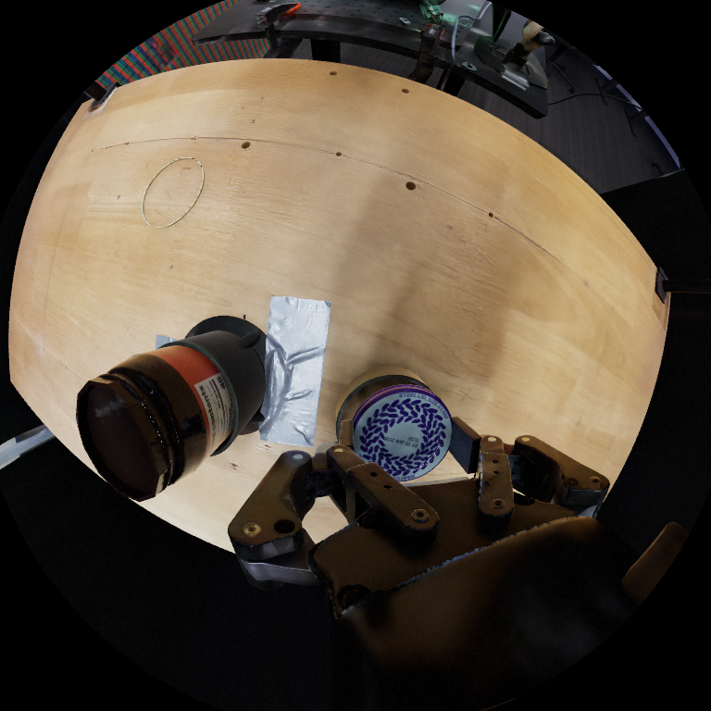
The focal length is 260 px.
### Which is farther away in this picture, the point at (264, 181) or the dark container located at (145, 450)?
The point at (264, 181).

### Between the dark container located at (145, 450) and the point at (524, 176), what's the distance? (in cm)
36.4 centimeters.

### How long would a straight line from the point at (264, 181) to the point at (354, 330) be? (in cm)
15.3 centimeters.

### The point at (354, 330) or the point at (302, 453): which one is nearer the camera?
The point at (302, 453).

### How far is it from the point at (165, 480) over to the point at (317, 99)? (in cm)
32.2 centimeters.

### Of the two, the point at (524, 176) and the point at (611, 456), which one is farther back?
The point at (611, 456).

